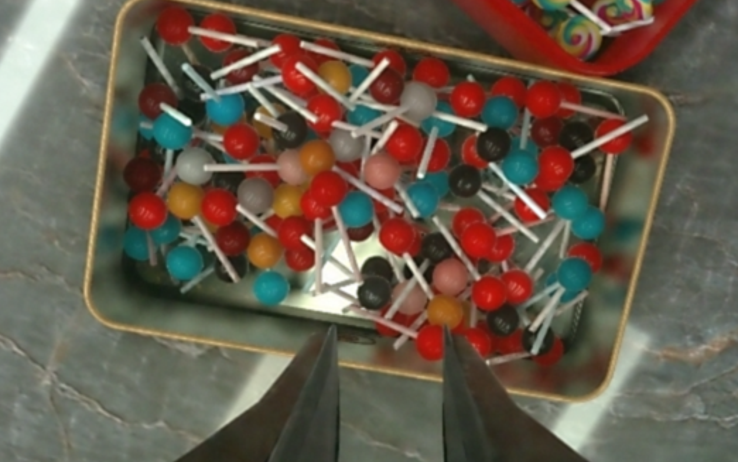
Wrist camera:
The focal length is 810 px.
the multicoloured lollipops @ (382, 161) distance to camera	11.8 inches.
viewer distance to point (559, 349)	13.0 inches.
camera depth of point (188, 99)	12.2 inches.
camera range to point (436, 201)	12.2 inches.
range to point (215, 362)	13.4 inches.
